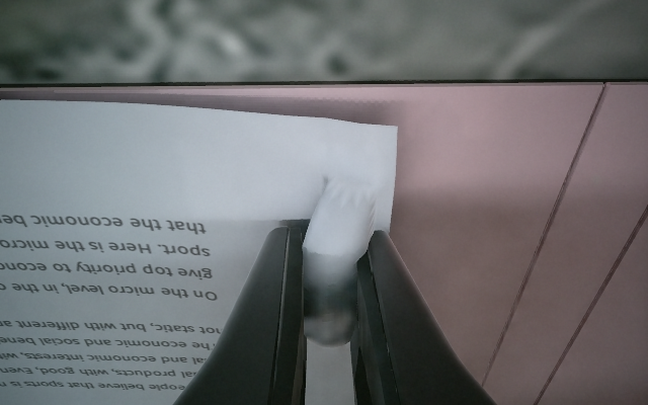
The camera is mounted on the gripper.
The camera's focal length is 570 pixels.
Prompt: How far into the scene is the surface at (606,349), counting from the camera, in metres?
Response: about 0.150 m

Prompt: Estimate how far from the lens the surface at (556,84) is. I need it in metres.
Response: about 0.092 m

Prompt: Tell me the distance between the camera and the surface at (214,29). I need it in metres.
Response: about 0.087 m

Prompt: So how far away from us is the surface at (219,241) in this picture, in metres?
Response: about 0.103 m

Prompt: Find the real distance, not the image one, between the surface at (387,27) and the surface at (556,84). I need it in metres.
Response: about 0.029 m

